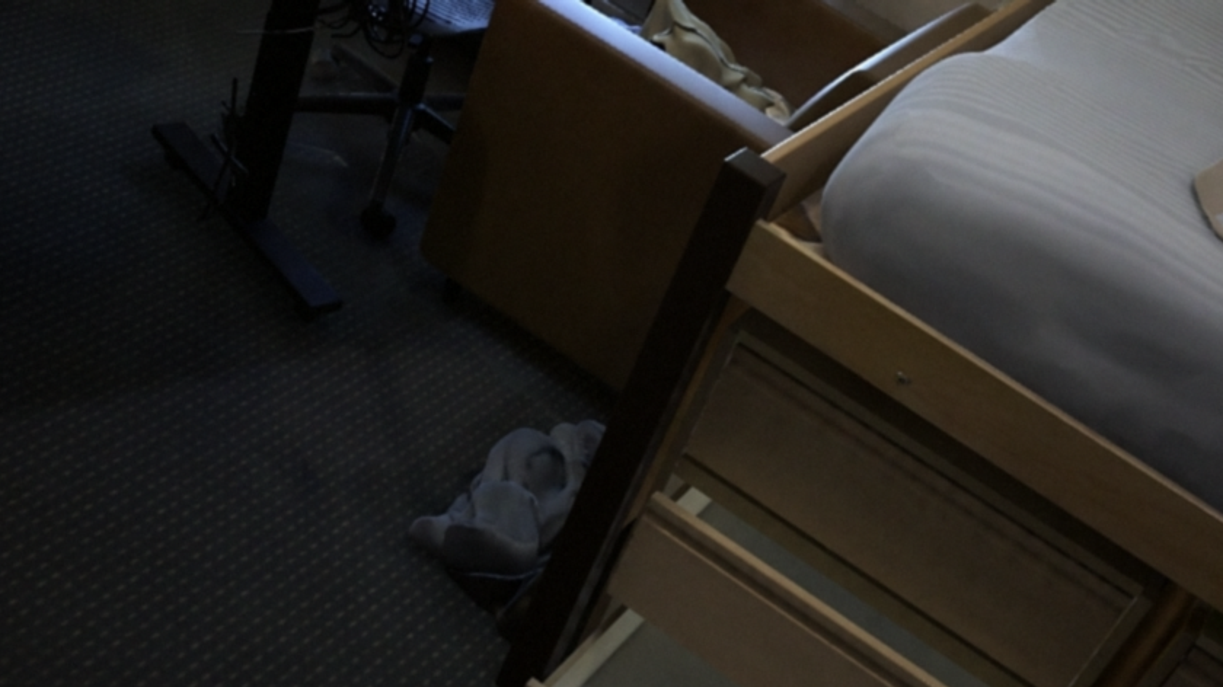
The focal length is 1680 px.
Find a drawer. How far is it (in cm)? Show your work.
Location: (1066, 616)
Opposite edges: (709, 398), (1096, 648)
Span in pixels = √((1096 - 709)² + (648 - 398)²) = 461 px
Actual span ≈ 60.8 cm
Depth = focal length · actual span / span in pixels = 1680 · 60.8 / 461 = 221.6 cm
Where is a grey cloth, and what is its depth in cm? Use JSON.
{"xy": [501, 505], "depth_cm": 280.1}
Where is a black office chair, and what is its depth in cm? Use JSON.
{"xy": [412, 109], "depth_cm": 360.0}
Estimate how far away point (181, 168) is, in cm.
333.2
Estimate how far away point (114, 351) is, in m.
2.937
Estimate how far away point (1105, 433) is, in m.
1.980
